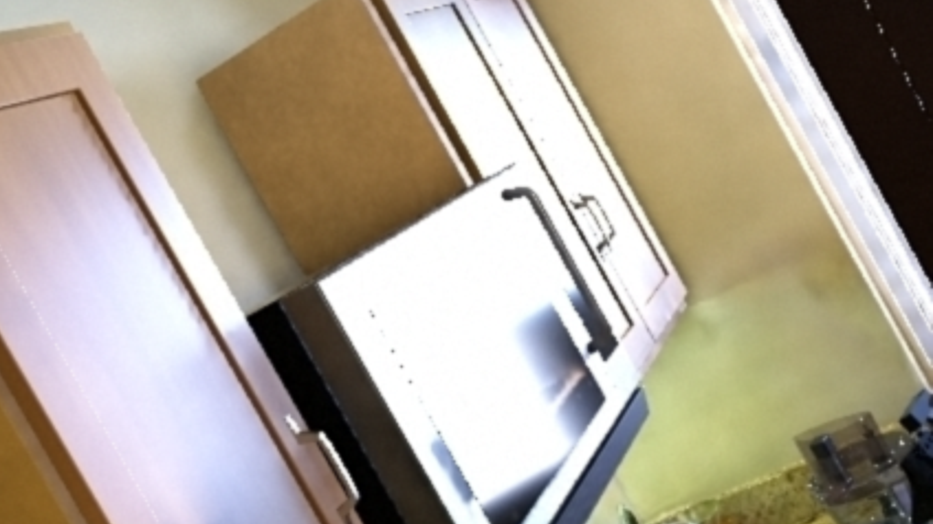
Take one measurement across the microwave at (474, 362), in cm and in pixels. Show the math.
Real span ≈ 36.5 cm
Edges: (398, 229), (558, 510)
Apparent span = √((558 - 398)² + (510 - 229)²) = 323 px
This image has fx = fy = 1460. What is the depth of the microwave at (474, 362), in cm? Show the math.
Distance = focal length · real span / apparent span = 1460 · 36.5 / 323 = 165.0 cm
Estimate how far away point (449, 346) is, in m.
1.598
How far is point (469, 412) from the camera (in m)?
1.563
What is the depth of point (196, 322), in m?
1.352
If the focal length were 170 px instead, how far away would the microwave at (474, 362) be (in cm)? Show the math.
Distance = focal length · real span / apparent span = 170 · 36.5 / 323 = 19.2 cm
